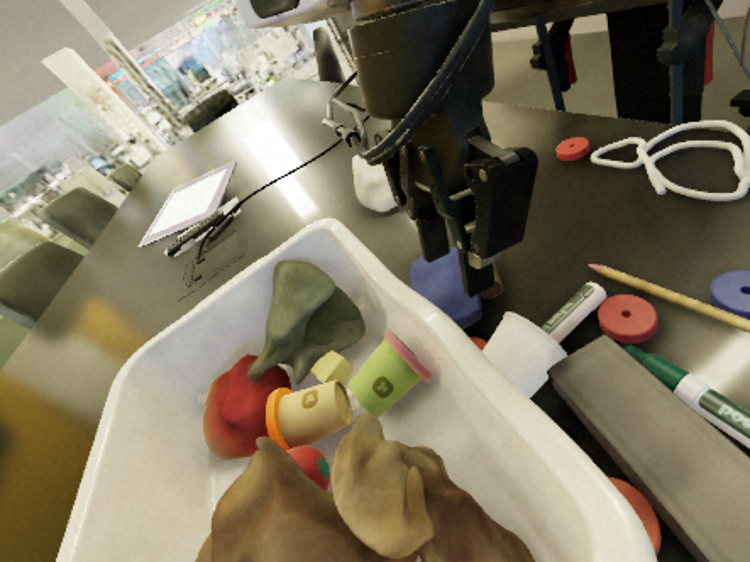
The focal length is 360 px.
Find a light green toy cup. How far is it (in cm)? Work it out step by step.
Location: (376, 386)
Edges: (359, 402), (402, 358)
Size in the image = √((402 - 359)² + (402 - 358)²) = 62 px
True size ≈ 4.8 cm
Depth = focal length · true size / size in the image = 360 · 4.8 / 62 = 27.9 cm
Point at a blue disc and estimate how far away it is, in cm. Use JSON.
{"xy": [744, 297], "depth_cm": 23.6}
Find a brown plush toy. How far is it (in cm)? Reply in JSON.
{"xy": [417, 505], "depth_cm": 17.9}
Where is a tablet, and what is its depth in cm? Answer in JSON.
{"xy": [207, 188], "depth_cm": 104.8}
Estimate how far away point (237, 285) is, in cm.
36.9
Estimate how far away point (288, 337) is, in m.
0.339
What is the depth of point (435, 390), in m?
0.292
